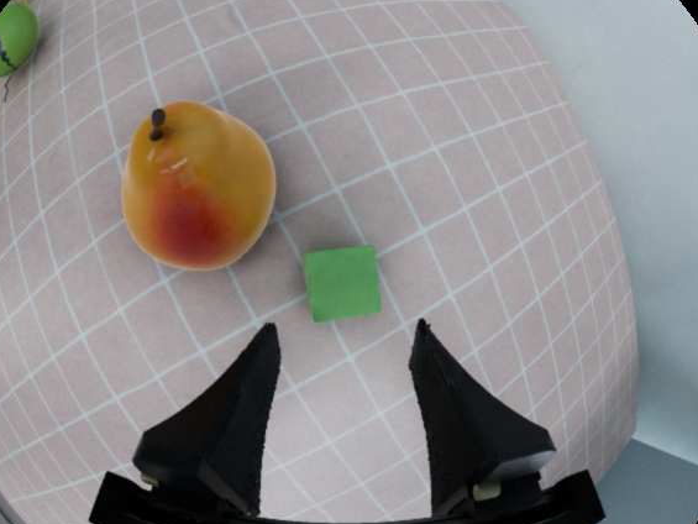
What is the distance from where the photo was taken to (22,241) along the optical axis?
0.403 feet

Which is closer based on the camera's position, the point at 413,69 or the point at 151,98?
the point at 151,98

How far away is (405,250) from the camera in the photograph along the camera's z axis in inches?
7.25

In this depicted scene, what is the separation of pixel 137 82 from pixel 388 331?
24.6 cm

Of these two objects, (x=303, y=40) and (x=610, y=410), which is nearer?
(x=303, y=40)

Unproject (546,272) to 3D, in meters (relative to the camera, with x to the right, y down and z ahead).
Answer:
(0.166, 0.007, 0.212)

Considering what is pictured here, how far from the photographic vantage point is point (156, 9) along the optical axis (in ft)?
0.480

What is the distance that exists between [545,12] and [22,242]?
0.528 meters

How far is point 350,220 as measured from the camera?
0.177 metres

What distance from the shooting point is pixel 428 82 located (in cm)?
19.2

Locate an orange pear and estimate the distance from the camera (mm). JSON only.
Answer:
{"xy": [206, 160], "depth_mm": 88}

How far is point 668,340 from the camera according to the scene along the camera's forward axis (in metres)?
0.218

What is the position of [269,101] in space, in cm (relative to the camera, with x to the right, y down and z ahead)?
(-5.0, -10.3, 16.7)

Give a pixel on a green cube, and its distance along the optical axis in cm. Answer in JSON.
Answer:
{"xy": [353, 276], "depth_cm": 14.2}

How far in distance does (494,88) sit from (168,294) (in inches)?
11.56

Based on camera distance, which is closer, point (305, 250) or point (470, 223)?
point (305, 250)

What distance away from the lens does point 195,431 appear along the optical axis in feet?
0.191

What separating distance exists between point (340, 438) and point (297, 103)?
8.60 inches

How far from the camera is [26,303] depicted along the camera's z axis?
122mm
